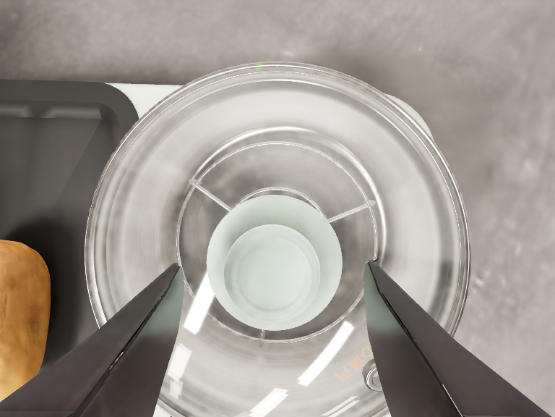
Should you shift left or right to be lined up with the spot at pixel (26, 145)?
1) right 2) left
2) left
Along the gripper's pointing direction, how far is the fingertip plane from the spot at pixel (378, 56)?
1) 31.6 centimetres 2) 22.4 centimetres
2) 22.4 centimetres
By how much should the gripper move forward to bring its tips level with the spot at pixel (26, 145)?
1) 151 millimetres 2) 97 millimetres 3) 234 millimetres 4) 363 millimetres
1) 151 millimetres
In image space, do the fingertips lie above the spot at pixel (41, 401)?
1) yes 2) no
1) yes
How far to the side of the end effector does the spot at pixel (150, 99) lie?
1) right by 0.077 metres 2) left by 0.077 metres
2) left by 0.077 metres
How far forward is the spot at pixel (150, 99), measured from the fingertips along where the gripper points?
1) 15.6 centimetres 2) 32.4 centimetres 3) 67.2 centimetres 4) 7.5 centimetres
1) 15.6 centimetres
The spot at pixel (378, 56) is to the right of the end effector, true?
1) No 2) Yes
2) Yes
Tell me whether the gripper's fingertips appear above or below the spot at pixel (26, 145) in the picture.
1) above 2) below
2) below
